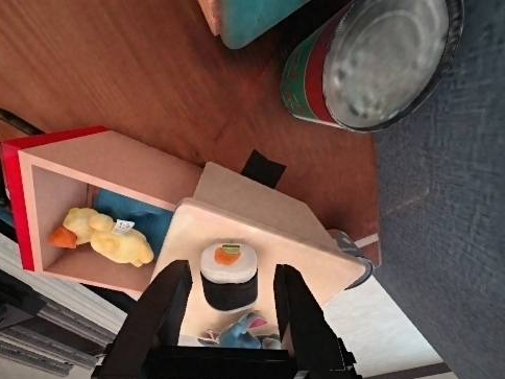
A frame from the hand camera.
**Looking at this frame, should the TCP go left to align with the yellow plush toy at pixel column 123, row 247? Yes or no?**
yes

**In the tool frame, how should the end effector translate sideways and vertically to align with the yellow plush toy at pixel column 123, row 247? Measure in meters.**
0.090 meters to the left, 0.010 meters down

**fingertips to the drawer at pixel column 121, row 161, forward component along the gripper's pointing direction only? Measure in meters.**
0.057 meters

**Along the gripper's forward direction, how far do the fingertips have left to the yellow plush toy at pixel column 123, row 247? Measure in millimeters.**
31 millimeters

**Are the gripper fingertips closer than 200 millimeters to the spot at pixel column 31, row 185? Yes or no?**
yes

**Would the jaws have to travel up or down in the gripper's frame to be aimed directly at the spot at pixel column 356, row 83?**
up

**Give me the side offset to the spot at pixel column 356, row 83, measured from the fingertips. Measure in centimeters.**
6.5 centimeters to the right

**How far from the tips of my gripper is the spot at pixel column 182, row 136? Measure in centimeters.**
13.8 centimeters

